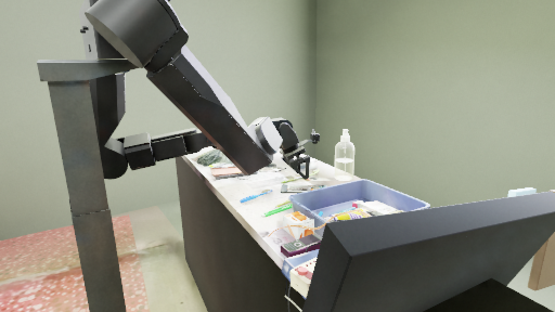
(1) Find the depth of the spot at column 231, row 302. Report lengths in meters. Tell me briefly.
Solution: The spot at column 231, row 302 sits about 1.27 m away.
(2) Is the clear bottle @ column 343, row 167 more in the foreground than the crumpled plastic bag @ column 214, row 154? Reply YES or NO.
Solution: YES
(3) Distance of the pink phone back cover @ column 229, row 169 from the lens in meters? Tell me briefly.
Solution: Roughly 1.37 m from the viewpoint.
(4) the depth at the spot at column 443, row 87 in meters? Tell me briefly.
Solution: Around 2.60 m.
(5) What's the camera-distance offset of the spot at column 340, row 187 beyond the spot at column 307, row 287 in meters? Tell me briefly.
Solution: Something like 0.46 m.
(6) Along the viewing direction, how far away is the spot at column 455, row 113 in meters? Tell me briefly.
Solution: Estimated at 2.55 m.
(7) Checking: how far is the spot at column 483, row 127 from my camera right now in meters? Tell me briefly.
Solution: Approximately 2.40 m.
